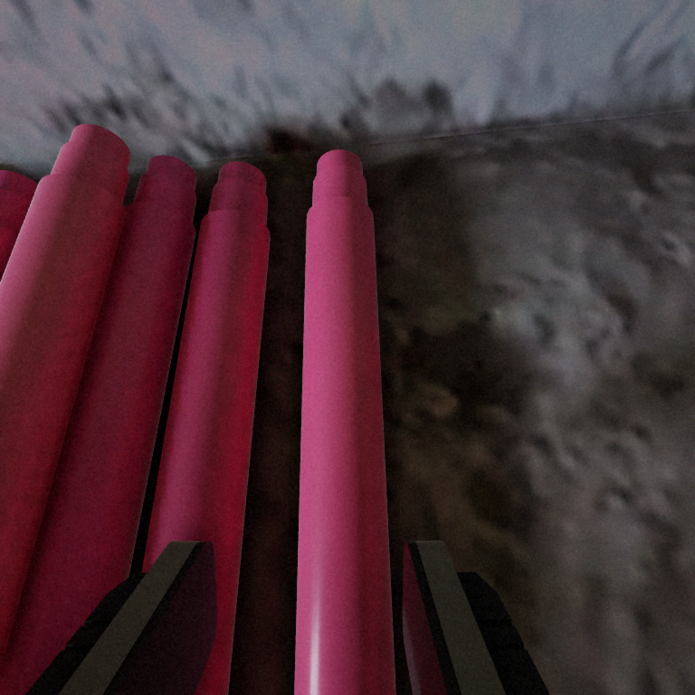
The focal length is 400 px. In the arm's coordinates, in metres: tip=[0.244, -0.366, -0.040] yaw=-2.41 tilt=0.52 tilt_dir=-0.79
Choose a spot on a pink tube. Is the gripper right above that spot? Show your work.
Pink tube: at (324, 650)
Where the gripper would land: (319, 580)
Offset right in the picture ≈ 0.002 m
Offset up in the picture ≈ -0.015 m
Picture right, in the arm's axes = (cos(yaw), sin(yaw)) = (cos(-2.41), sin(-2.41)) = (-0.744, -0.668)
Picture up, in the arm's axes = (-sin(yaw), cos(yaw)) = (0.668, -0.744)
Move = offset right × picture right + offset up × picture up = 0.002 × (-0.744, -0.668) + (-0.015) × (0.668, -0.744) = (-0.012, 0.010) m
Goal = tip + move = (0.244, -0.366) + (-0.012, 0.010) = (0.232, -0.356) m
Distance to move = √((-0.012)² + 0.010²) = 0.016 m
Lined up (within 0.02 m)? 0.016 < 0.02, so yes
